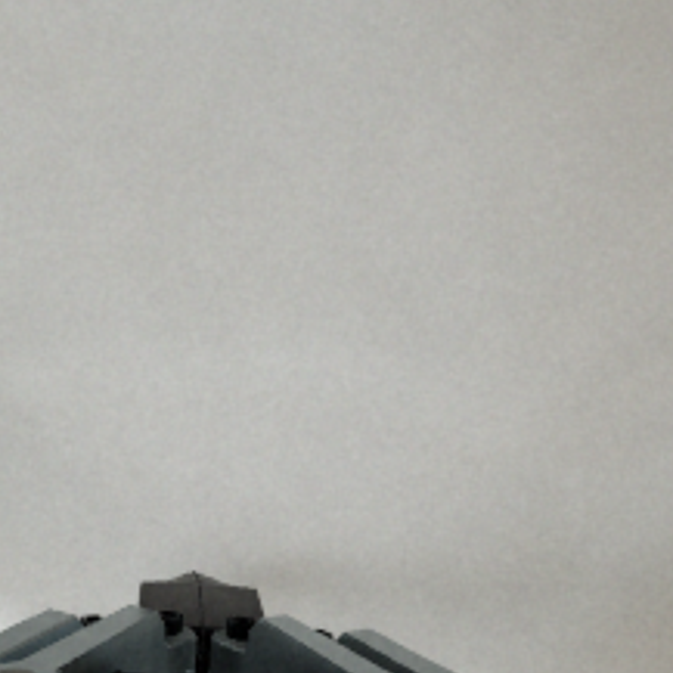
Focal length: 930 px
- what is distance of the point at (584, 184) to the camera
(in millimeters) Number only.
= 158
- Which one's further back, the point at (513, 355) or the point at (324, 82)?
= point at (513, 355)
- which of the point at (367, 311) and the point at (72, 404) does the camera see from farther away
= point at (72, 404)
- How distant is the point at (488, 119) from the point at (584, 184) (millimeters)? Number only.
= 19
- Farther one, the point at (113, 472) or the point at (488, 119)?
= point at (113, 472)
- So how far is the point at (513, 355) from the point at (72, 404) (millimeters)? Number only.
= 96
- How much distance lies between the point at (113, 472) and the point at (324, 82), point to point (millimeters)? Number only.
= 113
